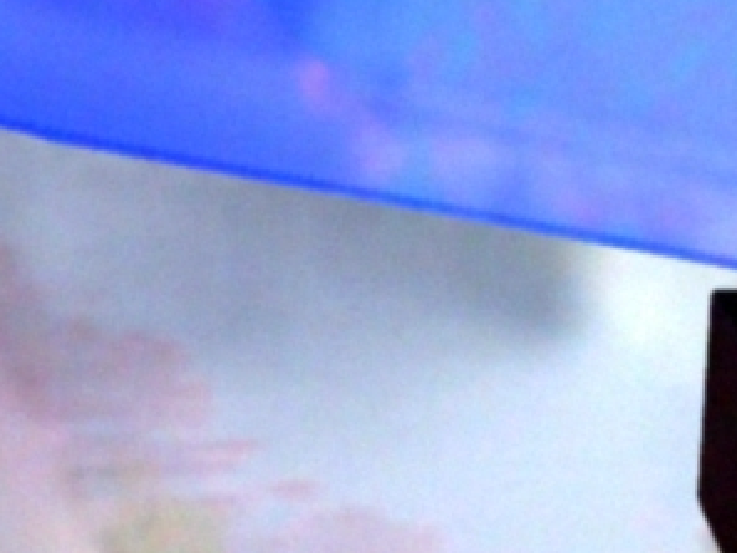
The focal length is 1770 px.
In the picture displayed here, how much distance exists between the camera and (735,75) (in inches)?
5.91

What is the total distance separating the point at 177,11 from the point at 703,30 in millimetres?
44

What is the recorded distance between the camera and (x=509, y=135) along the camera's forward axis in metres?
0.147

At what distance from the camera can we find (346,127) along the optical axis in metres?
0.142

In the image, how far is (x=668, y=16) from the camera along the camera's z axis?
0.147m

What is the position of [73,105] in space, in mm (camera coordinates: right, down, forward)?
(-23, -13, 136)

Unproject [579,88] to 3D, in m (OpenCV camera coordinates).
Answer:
(0.018, -0.016, 0.147)

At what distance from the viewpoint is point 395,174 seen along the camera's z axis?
0.473 ft

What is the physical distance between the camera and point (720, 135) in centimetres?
15.2

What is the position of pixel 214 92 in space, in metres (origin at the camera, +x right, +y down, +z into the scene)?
(-0.012, -0.014, 0.139)

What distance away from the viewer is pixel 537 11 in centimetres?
14.4

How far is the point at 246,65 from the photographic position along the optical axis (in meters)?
0.140

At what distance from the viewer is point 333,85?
0.142 meters
